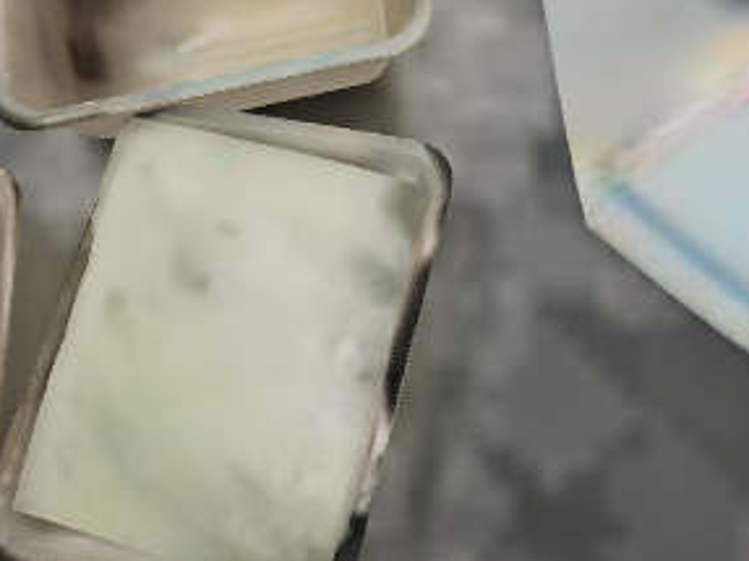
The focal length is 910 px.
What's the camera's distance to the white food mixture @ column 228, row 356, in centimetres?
32.1 centimetres from the camera.
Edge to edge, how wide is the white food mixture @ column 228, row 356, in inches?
Around 4.6 inches across.
